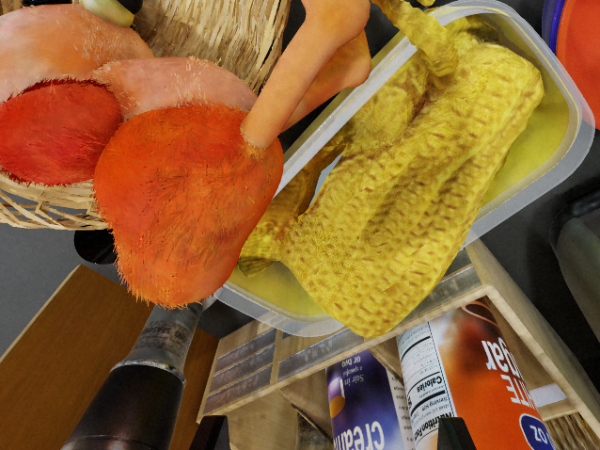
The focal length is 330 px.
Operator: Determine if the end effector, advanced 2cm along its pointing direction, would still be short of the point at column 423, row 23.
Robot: Yes
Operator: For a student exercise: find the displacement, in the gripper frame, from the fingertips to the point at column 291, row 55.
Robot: Travel 1cm left, 12cm up and 3cm forward.
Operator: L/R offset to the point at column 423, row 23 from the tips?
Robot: Roughly 4cm right for the point at column 423, row 23.
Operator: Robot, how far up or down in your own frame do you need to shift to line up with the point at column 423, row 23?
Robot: About 14cm up.
